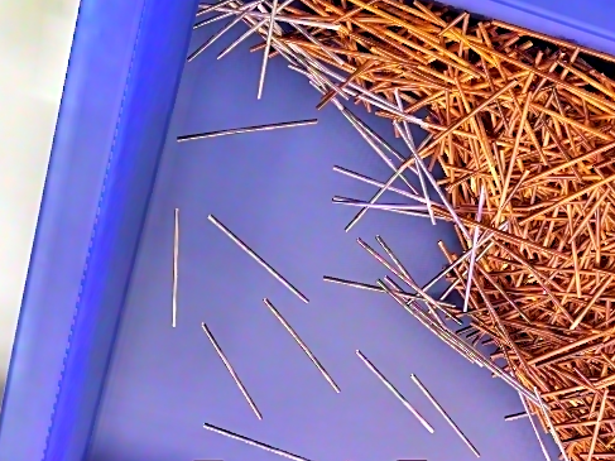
> What's the distance from my viewpoint to the spot at (491, 205)?
Roughly 18.1 centimetres.
> Please compare the spot at (8, 87) and the spot at (144, 121) and say which is nearer to the camera.
The spot at (144, 121).
> From this vantage point, how far off is the spot at (0, 174)?
Roughly 20.9 centimetres.
> How distant is the spot at (313, 255) from the spot at (491, 205)?
Roughly 4.2 centimetres.
> How far apart are the spot at (144, 121) and the spot at (0, 174) in real space, point to point?
Roughly 6.0 centimetres.
> What depth would a depth sensor at the camera report for the spot at (303, 28)?
Roughly 17.0 centimetres.
> Estimate how far from the lens the spot at (102, 264) is.
Roughly 17.6 centimetres.
> The spot at (313, 255) is how far from the camera?
Roughly 19.5 centimetres.
